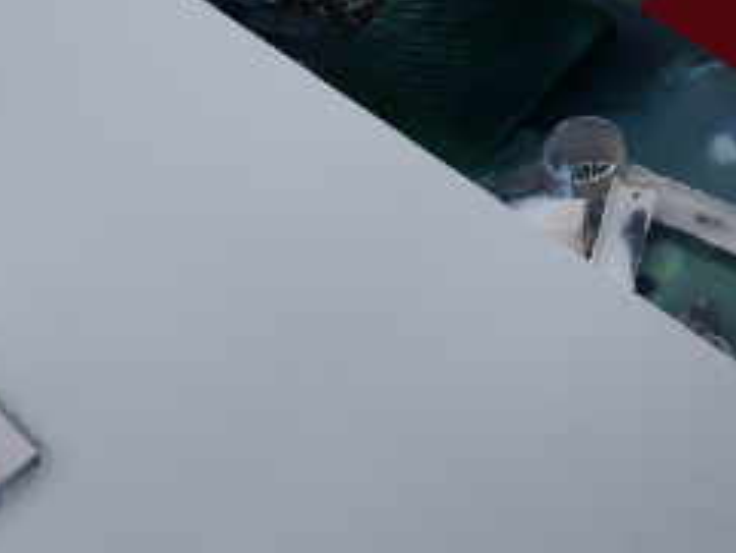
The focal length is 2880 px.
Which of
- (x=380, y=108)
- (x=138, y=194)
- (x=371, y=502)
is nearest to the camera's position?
(x=371, y=502)

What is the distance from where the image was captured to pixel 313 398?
143.9 centimetres

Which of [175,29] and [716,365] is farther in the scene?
[175,29]

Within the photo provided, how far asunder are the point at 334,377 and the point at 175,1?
0.284 meters

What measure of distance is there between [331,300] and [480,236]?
84 mm

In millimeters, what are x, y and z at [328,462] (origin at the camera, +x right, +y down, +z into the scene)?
(-19, 91, 1414)

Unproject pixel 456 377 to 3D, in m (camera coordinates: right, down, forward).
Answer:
(0.044, 0.050, 1.430)

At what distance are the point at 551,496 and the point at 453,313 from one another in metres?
0.123

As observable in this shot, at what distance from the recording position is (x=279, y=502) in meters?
1.406

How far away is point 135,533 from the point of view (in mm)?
1412

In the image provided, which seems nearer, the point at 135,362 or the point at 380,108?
the point at 135,362

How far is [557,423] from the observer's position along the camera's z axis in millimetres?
1402

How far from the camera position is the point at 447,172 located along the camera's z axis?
4.947ft

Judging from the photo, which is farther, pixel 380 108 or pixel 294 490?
pixel 380 108

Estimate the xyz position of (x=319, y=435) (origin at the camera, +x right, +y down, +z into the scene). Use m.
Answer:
(-0.024, 0.078, 1.425)

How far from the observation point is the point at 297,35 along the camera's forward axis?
86.66 inches

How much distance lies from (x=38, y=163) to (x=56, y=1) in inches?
4.64

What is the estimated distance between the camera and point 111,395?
1.464 m

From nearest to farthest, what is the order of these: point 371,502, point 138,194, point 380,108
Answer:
point 371,502 → point 138,194 → point 380,108

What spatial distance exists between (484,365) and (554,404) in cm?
4.4

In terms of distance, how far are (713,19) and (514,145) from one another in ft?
1.565

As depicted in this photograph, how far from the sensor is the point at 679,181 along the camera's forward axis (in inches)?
80.64

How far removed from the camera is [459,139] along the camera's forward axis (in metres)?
2.079
